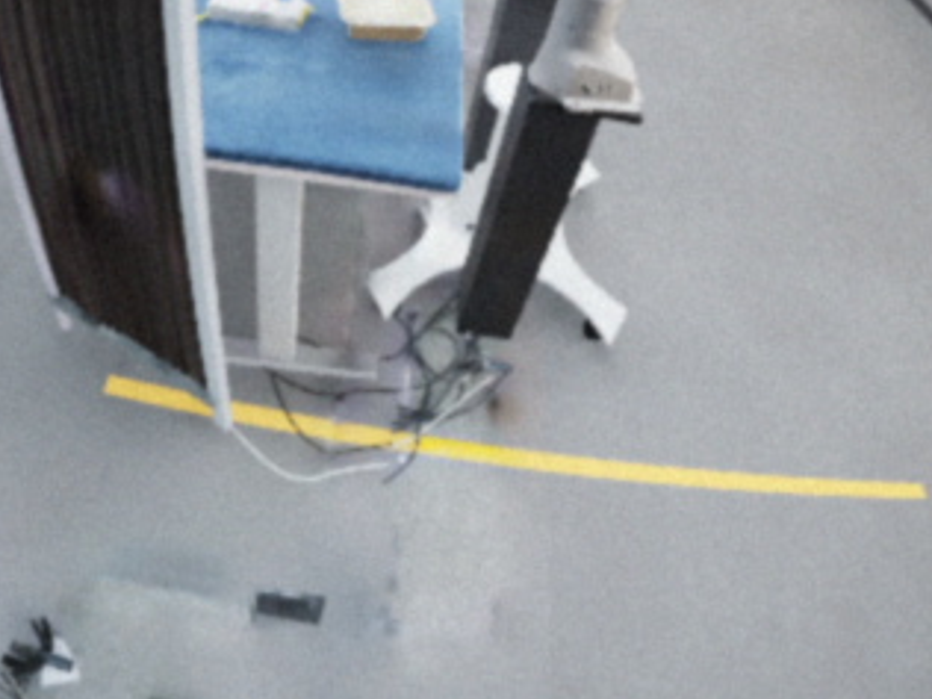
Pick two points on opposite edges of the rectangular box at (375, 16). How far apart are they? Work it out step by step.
Real size ≈ 17.8 cm
Edges: (342, 16), (432, 16)
Size in pixels = 432 − 342 = 90 px
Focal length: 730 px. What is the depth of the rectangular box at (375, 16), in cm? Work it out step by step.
Distance from the camera = focal length × real size / size in pixels = 730 × 17.8 / 90 = 144.4 cm
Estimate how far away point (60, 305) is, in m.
1.545
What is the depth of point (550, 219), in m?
1.492
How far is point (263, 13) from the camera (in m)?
1.283
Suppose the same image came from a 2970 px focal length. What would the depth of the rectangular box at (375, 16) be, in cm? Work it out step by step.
Distance from the camera = focal length × real size / size in pixels = 2970 × 17.8 / 90 = 587.4 cm
